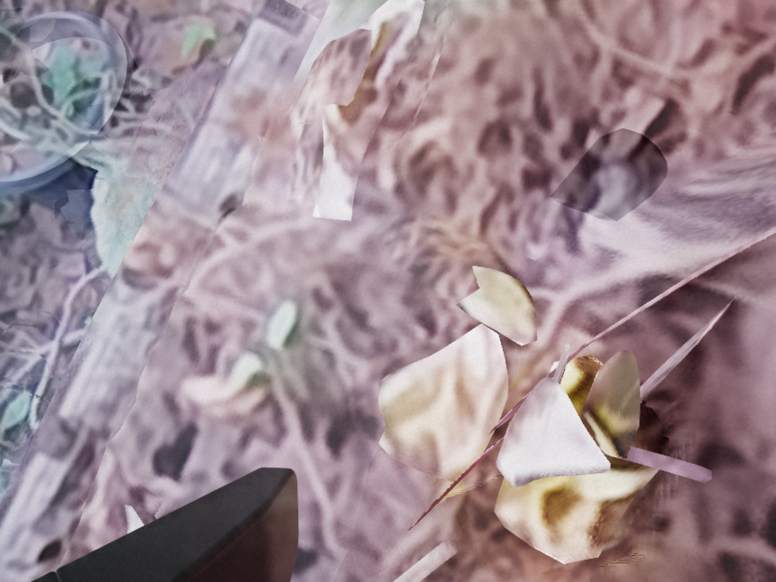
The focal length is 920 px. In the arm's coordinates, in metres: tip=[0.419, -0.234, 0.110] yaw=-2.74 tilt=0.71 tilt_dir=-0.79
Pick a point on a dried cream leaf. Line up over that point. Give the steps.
Dried cream leaf: pixel (449, 434)
Going straight down, the gripper lands at: (623, 569)
Offset right in the image ≈ -0.041 m
Offset up in the image ≈ 0.031 m
Image right, in the arm's axes = (cos(yaw), sin(yaw)) = (cos(-2.74), sin(-2.74)) = (-0.920, -0.391)
Image up, in the arm's axes = (-sin(yaw), cos(yaw)) = (0.391, -0.920)
Move = offset right · image right + offset up · image up = -0.041 · (-0.920, -0.391) + 0.031 · (0.391, -0.920) = (0.050, -0.012) m
New position = tip + move = (0.419, -0.234) + (0.050, -0.012) = (0.469, -0.246) m
Distance to move = √(0.050² + (-0.012)²) = 0.051 m
Already lined up (within 0.02 m)? 0.051 ≥ 0.02, so no
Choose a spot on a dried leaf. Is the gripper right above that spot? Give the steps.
Dried leaf: pixel (502, 314)
Going straight down, the gripper lands at: (623, 569)
Offset right in the image ≈ -0.031 m
Offset up in the image ≈ 0.059 m
Image right, in the arm's axes = (cos(yaw), sin(yaw)) = (cos(-2.74), sin(-2.74)) = (-0.920, -0.391)
Image up, in the arm's axes = (-sin(yaw), cos(yaw)) = (0.391, -0.920)
Move = offset right · image right + offset up · image up = -0.031 · (-0.920, -0.391) + 0.059 · (0.391, -0.920) = (0.052, -0.042) m
New position = tip + move = (0.419, -0.234) + (0.052, -0.042) = (0.471, -0.276) m
Distance to move = √(0.052² + (-0.042)²) = 0.067 m
Lined up (within 0.02 m)? 0.067 ≥ 0.02, so no
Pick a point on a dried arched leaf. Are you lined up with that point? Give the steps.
Dried arched leaf: pixel (340, 160)
Going straight down, the gripper lands at: (623, 569)
Offset right in the image ≈ -0.077 m
Offset up in the image ≈ 0.107 m
Image right, in the arm's axes = (cos(yaw), sin(yaw)) = (cos(-2.74), sin(-2.74)) = (-0.920, -0.391)
Image up, in the arm's axes = (-sin(yaw), cos(yaw)) = (0.391, -0.920)
Move = offset right · image right + offset up · image up = -0.077 · (-0.920, -0.391) + 0.107 · (0.391, -0.920) = (0.113, -0.068) m
New position = tip + move = (0.419, -0.234) + (0.113, -0.068) = (0.532, -0.302) m
Distance to move = √(0.113² + (-0.068)²) = 0.132 m
Lined up (within 0.02 m)? 0.132 ≥ 0.02, so no
